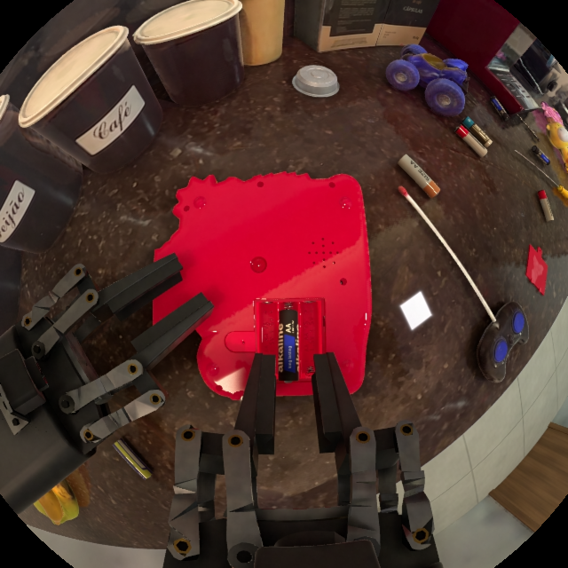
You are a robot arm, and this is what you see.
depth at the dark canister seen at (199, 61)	5.9 inches
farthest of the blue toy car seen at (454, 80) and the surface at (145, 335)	the blue toy car seen at (454, 80)
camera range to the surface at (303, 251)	6.6 inches
